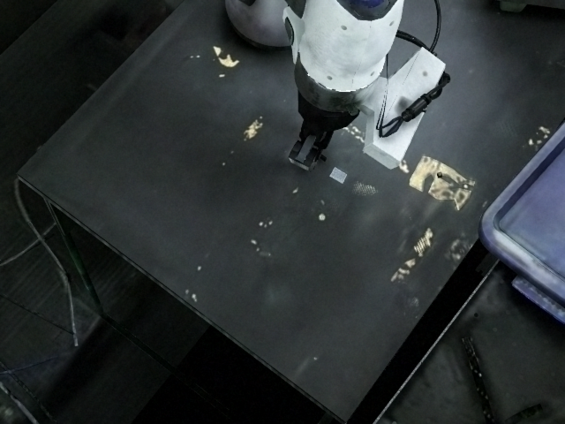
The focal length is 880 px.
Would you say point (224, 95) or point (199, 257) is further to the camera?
point (224, 95)

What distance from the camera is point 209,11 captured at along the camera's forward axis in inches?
46.63

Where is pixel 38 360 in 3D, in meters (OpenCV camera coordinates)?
(-0.481, 0.293, 1.743)

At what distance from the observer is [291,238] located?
1.073 m

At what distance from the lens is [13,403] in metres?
1.711

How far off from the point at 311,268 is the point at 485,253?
91.2 cm

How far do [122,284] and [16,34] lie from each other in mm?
650

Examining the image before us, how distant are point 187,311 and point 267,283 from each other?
0.778 metres

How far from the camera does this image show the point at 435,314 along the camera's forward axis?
5.988ft

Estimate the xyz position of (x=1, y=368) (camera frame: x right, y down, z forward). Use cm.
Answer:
(-55.1, 30.7, 173.3)

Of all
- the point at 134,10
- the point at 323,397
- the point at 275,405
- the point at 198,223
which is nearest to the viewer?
the point at 323,397

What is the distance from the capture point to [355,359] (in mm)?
1024

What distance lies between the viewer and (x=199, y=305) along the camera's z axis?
3.398ft

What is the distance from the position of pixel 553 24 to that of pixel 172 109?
533mm

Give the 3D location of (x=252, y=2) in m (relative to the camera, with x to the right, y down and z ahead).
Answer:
(-0.038, -0.262, 1.106)

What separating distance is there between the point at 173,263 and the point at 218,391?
746 mm

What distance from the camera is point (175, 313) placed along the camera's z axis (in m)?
1.796

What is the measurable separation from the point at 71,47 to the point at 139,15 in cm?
17.5

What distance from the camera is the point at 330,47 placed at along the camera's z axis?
32.16 inches

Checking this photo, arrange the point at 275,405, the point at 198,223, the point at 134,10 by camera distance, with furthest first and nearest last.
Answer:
1. the point at 134,10
2. the point at 275,405
3. the point at 198,223

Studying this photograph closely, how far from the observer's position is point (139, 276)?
1819mm

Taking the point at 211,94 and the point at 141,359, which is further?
the point at 141,359

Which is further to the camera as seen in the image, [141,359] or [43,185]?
[141,359]
